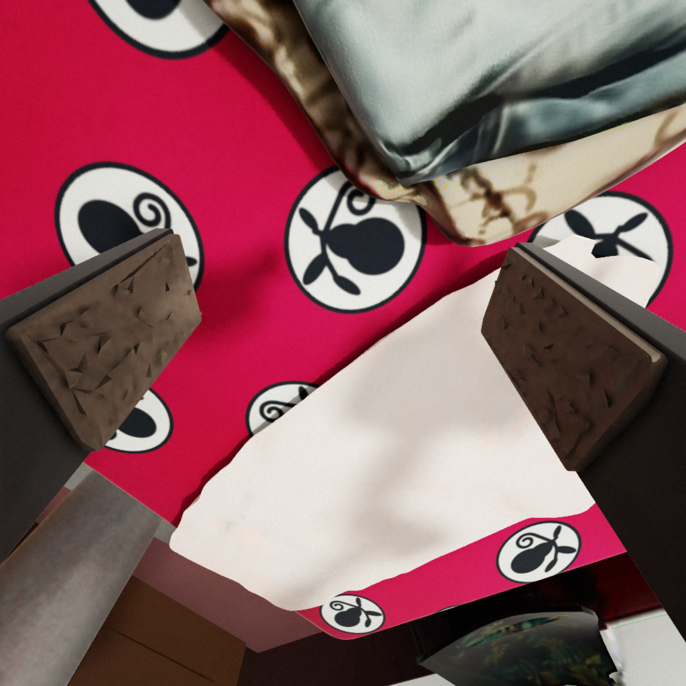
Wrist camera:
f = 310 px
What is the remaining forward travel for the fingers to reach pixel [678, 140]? 14.6 cm
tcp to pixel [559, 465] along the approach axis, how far 11.9 cm
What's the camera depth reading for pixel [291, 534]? 38.3 cm
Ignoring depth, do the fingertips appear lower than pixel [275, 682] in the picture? No
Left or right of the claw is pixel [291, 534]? Left
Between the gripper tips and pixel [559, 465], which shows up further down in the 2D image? Pixel [559, 465]
